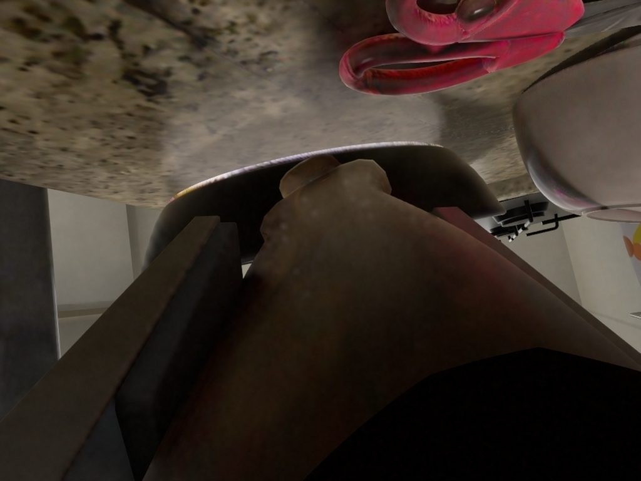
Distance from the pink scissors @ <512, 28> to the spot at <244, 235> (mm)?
126 millimeters

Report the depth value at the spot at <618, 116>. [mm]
178 millimeters

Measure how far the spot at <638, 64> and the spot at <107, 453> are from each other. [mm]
217 millimeters

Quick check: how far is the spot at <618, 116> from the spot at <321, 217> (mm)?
173 millimeters

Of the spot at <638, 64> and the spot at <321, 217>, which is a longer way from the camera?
the spot at <638, 64>

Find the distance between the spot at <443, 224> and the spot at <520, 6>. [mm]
131 millimeters

